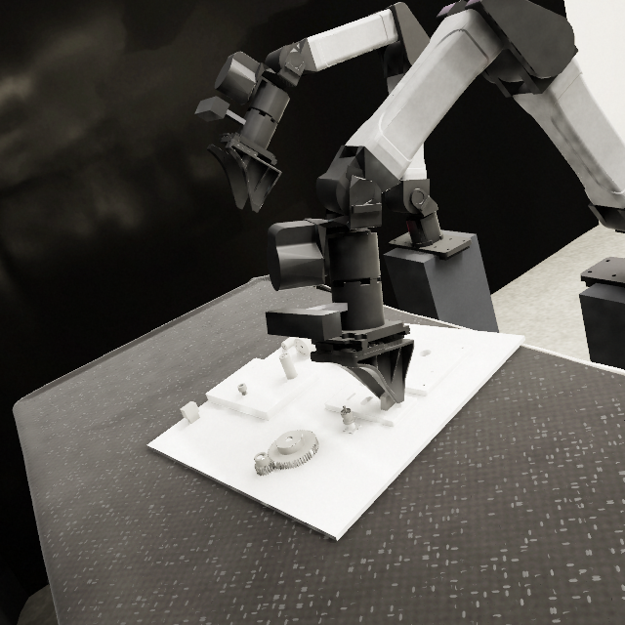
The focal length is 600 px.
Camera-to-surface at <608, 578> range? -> It's roughly 453 millimetres from the lens.
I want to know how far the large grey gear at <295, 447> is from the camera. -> I'd estimate 703 millimetres.
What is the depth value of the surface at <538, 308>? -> 2522 millimetres or so.
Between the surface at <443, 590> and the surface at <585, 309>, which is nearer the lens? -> The surface at <443, 590> is closer to the camera.
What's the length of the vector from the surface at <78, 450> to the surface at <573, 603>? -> Straight line: 731 millimetres.
